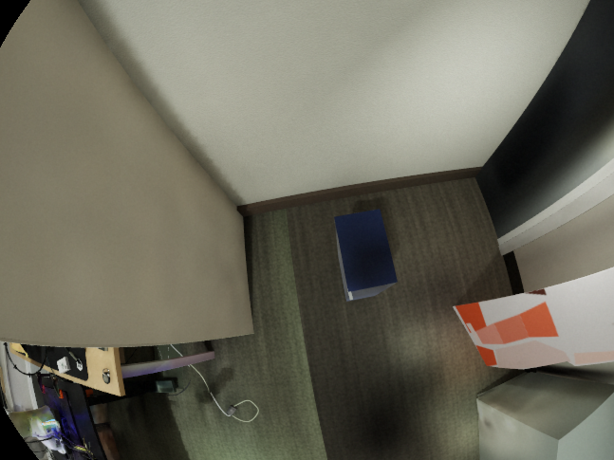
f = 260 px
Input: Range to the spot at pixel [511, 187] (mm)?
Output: 1039
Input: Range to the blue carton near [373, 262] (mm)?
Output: 752
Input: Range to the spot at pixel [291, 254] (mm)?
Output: 1394
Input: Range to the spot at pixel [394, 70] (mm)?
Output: 668
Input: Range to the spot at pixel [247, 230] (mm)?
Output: 1478
